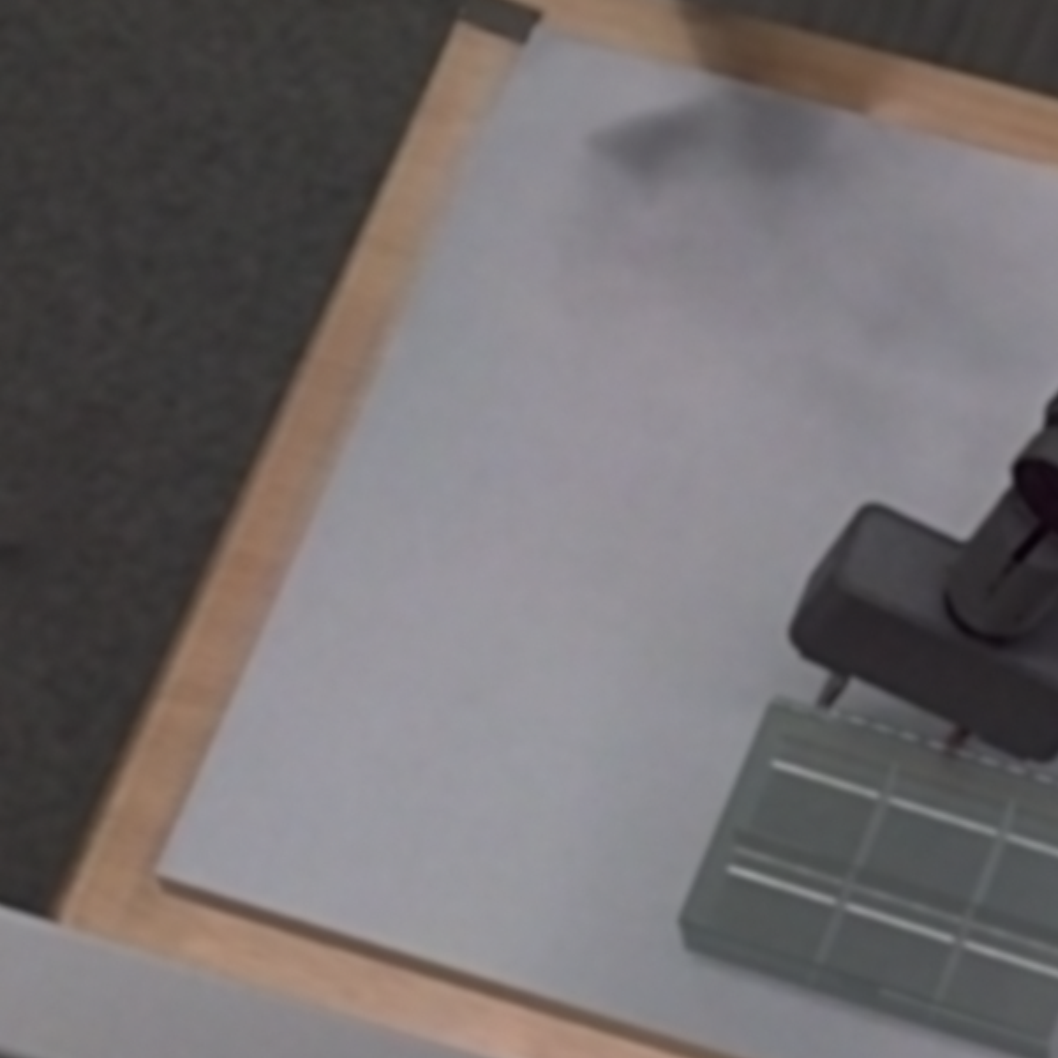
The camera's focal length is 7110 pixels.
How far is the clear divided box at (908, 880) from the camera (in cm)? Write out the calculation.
Actual size ≈ 13.1 cm
Endpoints: (867, 1010), (953, 744)
Apparent size = sqrt((953 - 867)^2 + (1010 - 744)^2) = 280 px
Depth = focal length * actual size / apparent size = 7110 * 13.1 / 280 = 332.6 cm
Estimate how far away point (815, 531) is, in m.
3.403
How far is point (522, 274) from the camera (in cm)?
349.3
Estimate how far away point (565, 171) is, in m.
3.519
